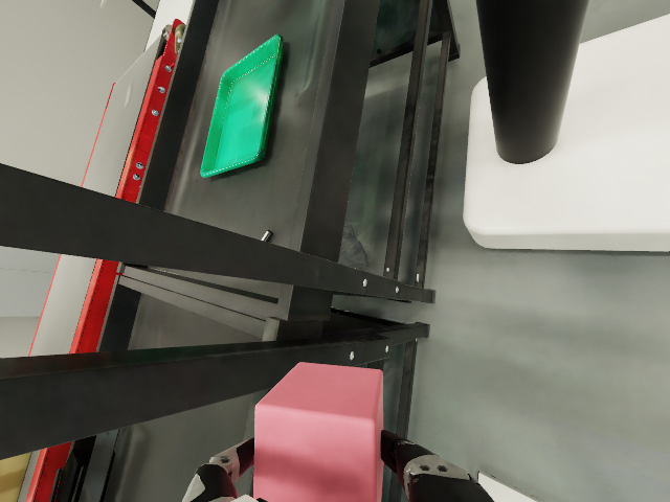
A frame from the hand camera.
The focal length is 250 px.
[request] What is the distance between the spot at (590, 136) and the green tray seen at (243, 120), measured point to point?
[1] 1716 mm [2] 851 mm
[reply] 2
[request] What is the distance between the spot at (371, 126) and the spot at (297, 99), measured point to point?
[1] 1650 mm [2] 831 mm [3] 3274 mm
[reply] 2
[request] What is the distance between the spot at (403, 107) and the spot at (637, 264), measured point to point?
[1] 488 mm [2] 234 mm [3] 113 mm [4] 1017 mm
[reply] 4
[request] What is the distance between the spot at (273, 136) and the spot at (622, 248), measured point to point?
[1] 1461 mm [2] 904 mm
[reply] 2
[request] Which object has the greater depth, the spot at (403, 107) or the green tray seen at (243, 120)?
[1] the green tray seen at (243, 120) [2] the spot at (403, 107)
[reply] 2
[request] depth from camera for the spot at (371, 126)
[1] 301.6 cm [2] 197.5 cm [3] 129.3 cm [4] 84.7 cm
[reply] 3
